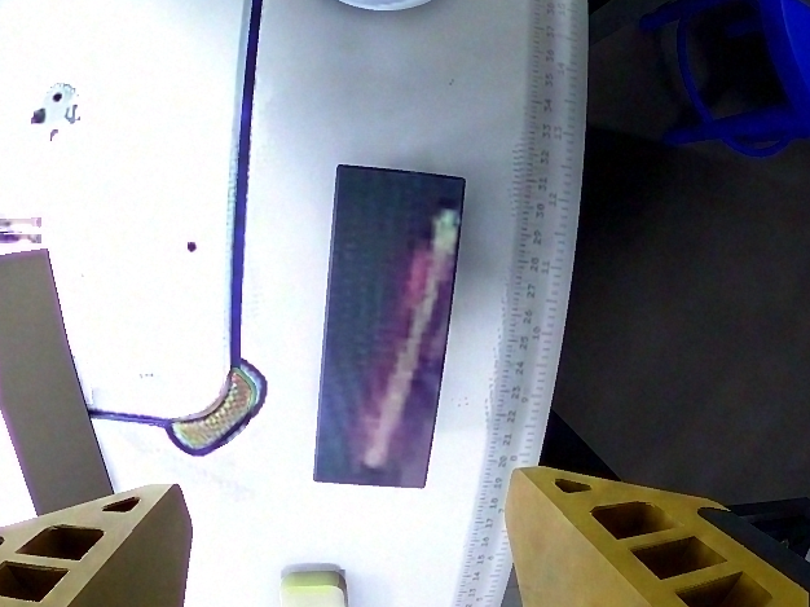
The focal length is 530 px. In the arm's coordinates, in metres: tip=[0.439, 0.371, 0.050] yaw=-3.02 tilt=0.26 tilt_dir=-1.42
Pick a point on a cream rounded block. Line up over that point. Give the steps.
Cream rounded block: at (316, 602)
Going straight down, the gripper lands at: (343, 387)
Error right in the picture ≈ -0.017 m
Error up in the picture ≈ -0.106 m
Picture right, in the arm's axes = (cos(yaw), sin(yaw)) = (cos(-3.02), sin(-3.02)) = (-0.993, -0.121)
Picture up, in the arm's axes = (-sin(yaw), cos(yaw)) = (0.121, -0.993)
Move = error right × picture right + error up × picture up = -0.017 × (-0.993, -0.121) + (-0.106) × (0.121, -0.993) = (0.004, 0.107) m
New position = tip + move = (0.439, 0.371) + (0.004, 0.107) = (0.443, 0.478) m
Distance to move = √(0.004² + 0.107²) = 0.107 m
Lined up to begin with (within 0.02 m)? 0.107 ≥ 0.02, so no
